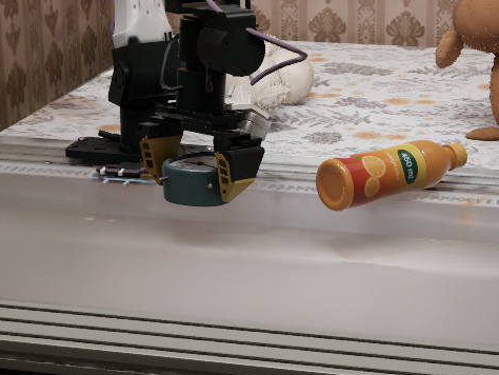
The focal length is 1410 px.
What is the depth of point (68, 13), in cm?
237.3
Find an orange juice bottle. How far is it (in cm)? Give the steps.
Pixel: (354, 175)
Endpoints: (381, 149), (392, 195)
Apparent size = √((392 - 381)² + (195 - 149)²) = 47 px
Physical size ≈ 5.5 cm
Depth = focal length · physical size / apparent size = 1410 · 5.5 / 47 = 165.0 cm
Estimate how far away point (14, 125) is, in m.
2.010
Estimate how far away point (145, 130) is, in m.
1.670
